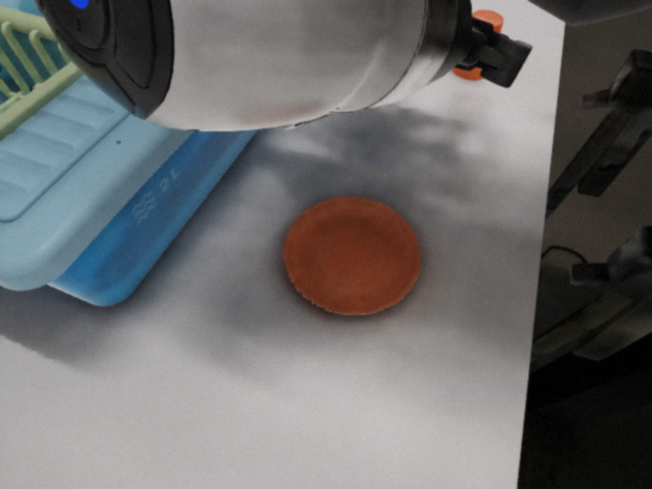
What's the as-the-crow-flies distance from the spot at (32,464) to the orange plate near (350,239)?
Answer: About 0.234 m.
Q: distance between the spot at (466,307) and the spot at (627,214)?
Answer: About 1.175 m.
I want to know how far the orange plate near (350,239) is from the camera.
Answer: About 0.295 m.
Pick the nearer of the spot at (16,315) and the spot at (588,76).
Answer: The spot at (16,315).
